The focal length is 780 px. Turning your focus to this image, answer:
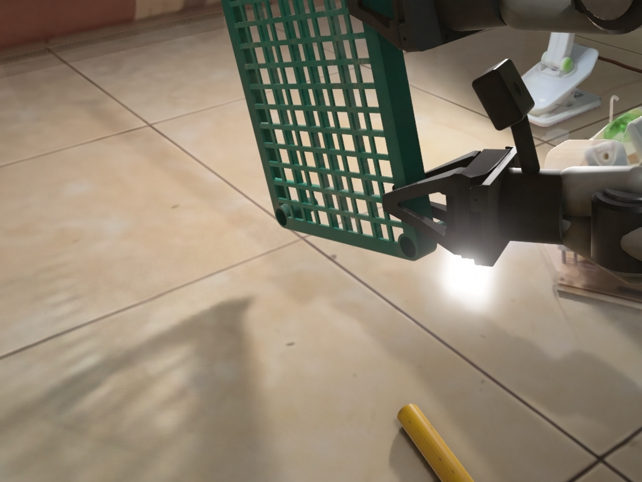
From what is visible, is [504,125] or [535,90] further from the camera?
[535,90]

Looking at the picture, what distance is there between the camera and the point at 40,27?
144.7cm

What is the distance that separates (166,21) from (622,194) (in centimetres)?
128.4

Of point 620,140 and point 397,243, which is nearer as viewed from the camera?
point 397,243

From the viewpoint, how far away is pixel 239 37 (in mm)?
761

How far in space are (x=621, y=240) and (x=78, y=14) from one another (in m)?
1.24

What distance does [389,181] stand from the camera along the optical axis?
653mm

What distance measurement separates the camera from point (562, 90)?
1.15 meters

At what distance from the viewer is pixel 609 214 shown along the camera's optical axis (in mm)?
524

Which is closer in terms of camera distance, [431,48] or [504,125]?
[431,48]

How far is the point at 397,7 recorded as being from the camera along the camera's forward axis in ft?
1.77

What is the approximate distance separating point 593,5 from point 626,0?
0.96 inches

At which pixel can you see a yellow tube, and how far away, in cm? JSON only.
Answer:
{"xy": [410, 415], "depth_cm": 63.3}

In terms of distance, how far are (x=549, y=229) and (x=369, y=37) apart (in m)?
0.20

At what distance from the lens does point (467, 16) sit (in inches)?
20.08

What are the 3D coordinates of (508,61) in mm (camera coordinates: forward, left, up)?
(580, -139, 133)

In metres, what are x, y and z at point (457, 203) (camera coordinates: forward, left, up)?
(0.596, -0.104, 0.029)

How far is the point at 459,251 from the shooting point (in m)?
0.61
